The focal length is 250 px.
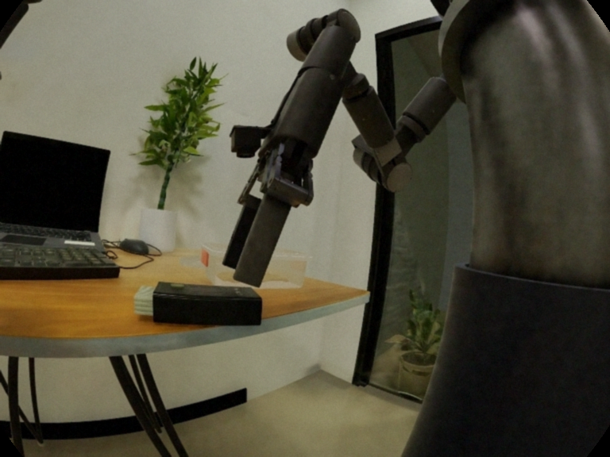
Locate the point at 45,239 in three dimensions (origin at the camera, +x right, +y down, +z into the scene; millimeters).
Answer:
(-508, 21, 300)

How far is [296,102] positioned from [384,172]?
32.2 cm

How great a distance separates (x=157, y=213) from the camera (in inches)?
21.67

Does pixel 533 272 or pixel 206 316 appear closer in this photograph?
pixel 533 272

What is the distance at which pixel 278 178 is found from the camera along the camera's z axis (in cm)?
16.1

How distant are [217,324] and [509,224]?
0.203m

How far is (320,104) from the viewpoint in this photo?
196mm

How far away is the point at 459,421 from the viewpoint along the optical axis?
74 millimetres

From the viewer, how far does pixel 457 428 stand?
0.073m

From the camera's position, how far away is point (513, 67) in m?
0.070

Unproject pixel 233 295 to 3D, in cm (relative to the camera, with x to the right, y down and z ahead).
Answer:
(-5.9, 5.5, 19.6)

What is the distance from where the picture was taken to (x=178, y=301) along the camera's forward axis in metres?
0.168

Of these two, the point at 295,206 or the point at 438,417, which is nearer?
the point at 438,417

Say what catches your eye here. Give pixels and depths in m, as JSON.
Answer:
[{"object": "tall plant", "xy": [159, 222], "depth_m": 0.554}, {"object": "black keyboard", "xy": [81, 268], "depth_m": 0.208}]

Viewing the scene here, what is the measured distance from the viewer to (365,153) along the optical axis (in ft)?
1.774

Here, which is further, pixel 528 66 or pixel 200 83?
pixel 200 83

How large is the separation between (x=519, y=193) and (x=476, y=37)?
0.098m

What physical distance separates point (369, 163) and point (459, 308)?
1.509 ft
